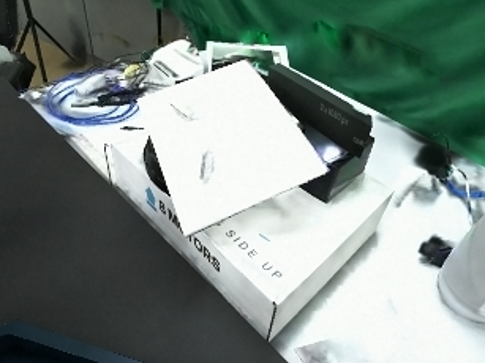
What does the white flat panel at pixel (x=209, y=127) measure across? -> around 21.3 cm
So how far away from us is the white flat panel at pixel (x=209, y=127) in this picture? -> around 57.7 cm
